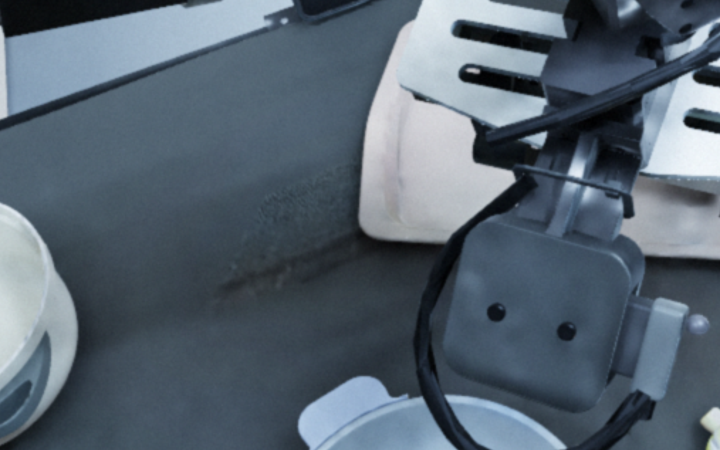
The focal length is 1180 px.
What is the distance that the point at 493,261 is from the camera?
0.326 metres

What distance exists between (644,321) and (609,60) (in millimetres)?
71

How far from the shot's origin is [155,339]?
0.554m

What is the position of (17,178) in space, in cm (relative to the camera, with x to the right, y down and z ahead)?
(-18.2, -2.5, 62.8)

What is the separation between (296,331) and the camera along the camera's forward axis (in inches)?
21.38

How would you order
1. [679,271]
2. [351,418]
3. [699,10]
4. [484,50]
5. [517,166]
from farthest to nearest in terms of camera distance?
[679,271] > [351,418] > [484,50] > [517,166] > [699,10]

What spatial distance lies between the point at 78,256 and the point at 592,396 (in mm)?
339

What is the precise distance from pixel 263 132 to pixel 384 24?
0.303 ft

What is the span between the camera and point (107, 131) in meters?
0.635

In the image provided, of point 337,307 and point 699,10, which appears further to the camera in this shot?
point 337,307

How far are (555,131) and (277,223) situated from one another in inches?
10.26

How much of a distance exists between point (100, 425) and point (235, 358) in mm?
67

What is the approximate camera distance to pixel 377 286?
549 millimetres

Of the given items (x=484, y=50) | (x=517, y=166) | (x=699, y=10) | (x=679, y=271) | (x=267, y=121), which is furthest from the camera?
(x=267, y=121)

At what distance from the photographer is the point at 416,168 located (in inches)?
22.85

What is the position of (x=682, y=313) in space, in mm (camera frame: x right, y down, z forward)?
(85, 23, 314)

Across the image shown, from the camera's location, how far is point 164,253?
58.2 cm

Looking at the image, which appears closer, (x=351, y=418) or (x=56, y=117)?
(x=351, y=418)

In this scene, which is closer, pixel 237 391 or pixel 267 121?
pixel 237 391

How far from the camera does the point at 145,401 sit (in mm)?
537

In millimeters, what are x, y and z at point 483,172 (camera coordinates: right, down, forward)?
(60, -25, 572)

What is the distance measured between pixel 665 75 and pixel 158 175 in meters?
0.358

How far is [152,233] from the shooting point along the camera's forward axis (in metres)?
0.590
